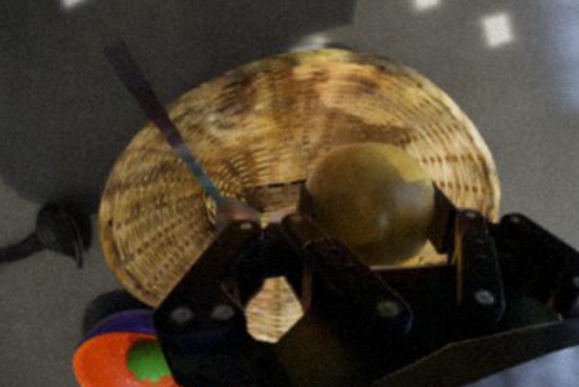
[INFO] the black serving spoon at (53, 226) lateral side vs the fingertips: left
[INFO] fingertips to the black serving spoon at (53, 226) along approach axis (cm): 1.6
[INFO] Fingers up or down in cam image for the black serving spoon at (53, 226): down
